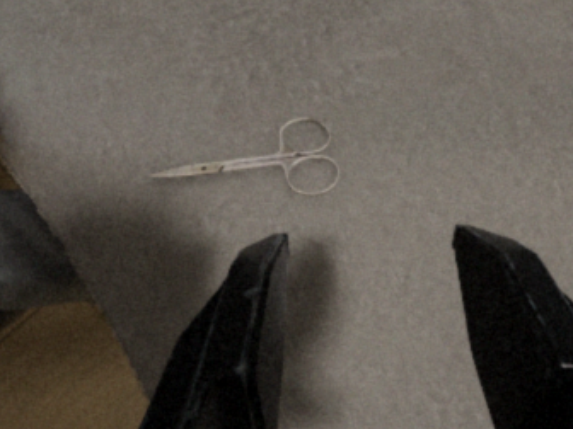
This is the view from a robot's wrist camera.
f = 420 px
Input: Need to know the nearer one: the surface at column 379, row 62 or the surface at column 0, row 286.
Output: the surface at column 379, row 62
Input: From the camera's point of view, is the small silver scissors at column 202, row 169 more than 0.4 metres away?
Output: no
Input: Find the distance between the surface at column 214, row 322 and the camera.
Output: 0.064 metres
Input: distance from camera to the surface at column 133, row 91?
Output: 0.224 metres
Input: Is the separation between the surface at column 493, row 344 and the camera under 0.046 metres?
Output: no
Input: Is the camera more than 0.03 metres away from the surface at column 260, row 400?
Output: yes
